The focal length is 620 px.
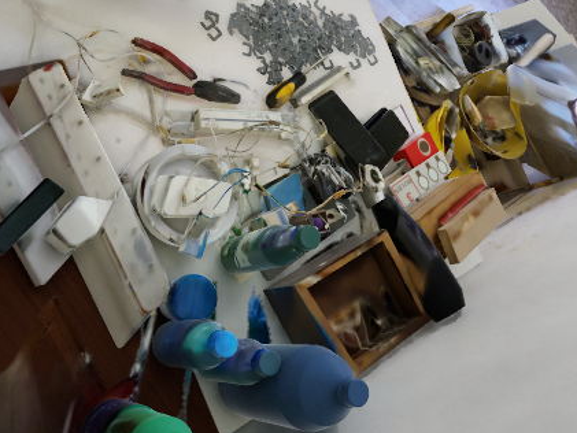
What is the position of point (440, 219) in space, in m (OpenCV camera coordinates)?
(0.277, 0.006, 1.121)

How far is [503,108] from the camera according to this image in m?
1.558

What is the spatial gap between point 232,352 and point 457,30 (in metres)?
1.150

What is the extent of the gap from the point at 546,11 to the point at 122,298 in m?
1.665

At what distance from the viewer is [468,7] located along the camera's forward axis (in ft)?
5.251

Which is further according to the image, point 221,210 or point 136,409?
point 221,210

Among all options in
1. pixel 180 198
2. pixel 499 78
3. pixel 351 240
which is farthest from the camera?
pixel 499 78

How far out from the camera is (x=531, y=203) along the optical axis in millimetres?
1609

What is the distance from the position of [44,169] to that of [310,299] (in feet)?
1.385

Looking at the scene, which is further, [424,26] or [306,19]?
[424,26]

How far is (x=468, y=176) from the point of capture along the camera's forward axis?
3.946ft

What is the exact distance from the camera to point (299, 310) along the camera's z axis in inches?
37.60

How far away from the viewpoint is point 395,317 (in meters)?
1.063

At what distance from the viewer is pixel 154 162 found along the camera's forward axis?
0.907m

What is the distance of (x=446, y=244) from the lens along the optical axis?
1083 millimetres

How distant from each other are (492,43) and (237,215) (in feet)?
3.317

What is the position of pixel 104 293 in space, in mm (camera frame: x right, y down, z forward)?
(-256, 108, 872)
